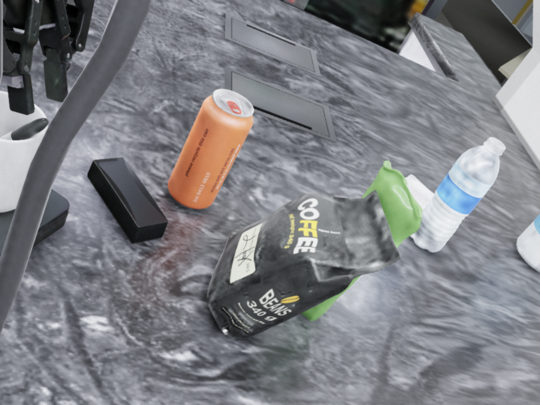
Q1. Width across the small black box @ [111, 183], please. Answer in inches. Answer in JSON.
A1. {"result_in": 2.0}

Q2. To pick up the orange can @ [190, 177], how wide is it across? Answer in inches. Answer in JSON.
A2. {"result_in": 2.5}

Q3. The black coffee bag @ [291, 268] length? Answer in inches. Answer in JSON.
A3. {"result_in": 8.5}

Q4. Whats the length of the orange can @ [190, 177]
Answer in inches. Answer in JSON.
A4. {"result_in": 6.3}

Q5. Where along the depth axis is the small black box @ [111, 183], counting from the camera? Answer in inches. Answer in JSON.
A5. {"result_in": 28.7}

Q6. Can you tell me whether the clear plastic bottle @ [460, 191] or the black coffee bag @ [291, 268] is closer to the camera? Answer in JSON.
A6. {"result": "black coffee bag"}

